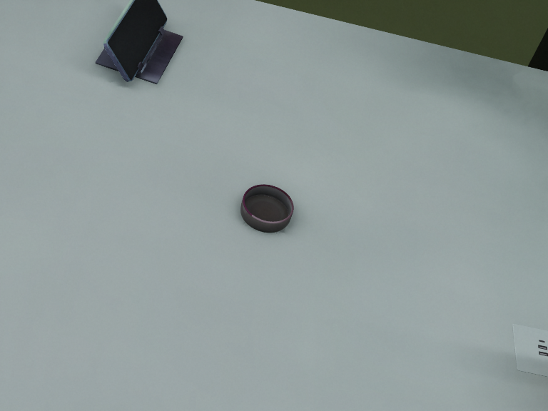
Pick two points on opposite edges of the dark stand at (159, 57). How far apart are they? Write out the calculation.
Actual size ≈ 3.3 cm
Edge pixels: (149, 51), (168, 62)
Size in the image = √((168 - 149)² + (62 - 51)²) = 22 px
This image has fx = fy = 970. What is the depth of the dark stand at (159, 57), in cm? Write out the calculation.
Distance from the camera = focal length · actual size / size in the image = 970 · 3.3 / 22 = 145.5 cm
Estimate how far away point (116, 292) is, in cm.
114.0
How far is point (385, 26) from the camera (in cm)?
296.4
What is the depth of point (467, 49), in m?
2.97
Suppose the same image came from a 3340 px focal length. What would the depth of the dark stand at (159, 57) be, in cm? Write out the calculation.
Distance from the camera = focal length · actual size / size in the image = 3340 · 3.3 / 22 = 501.0 cm
